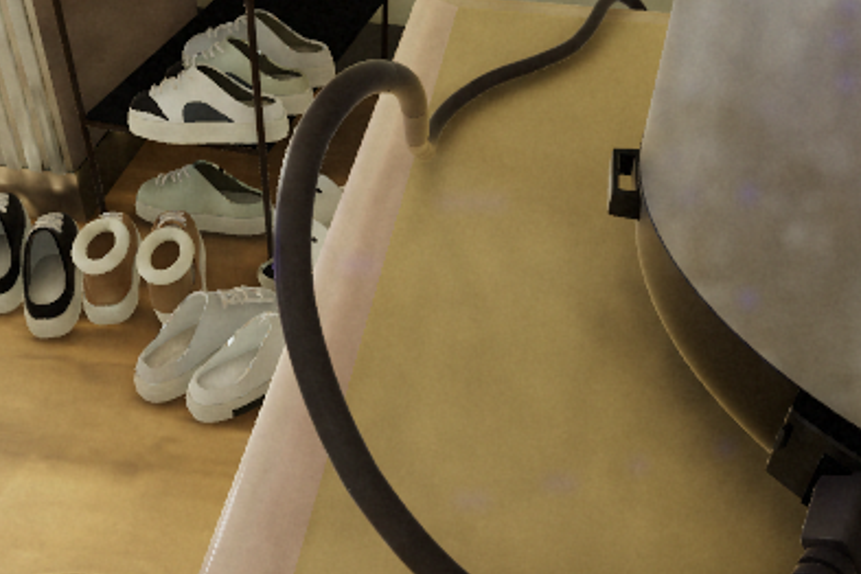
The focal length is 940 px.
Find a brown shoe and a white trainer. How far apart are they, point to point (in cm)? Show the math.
Brown shoe: at (110, 263), depth ~ 137.0 cm
White trainer: at (231, 110), depth ~ 139.7 cm
Offset in the image plane ~ 28.7 cm
Depth offset = 139.7 - 137.0 = 2.7 cm
Total distance = sqrt(offset in the image plane**2 + depth offset**2) = sqrt(28.7**2 + 2.7**2) = 28.8 cm
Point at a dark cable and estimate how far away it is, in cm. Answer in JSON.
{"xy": [419, 553], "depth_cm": 17.7}
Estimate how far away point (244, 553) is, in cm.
24.0
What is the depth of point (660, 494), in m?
0.254
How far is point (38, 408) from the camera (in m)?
1.311
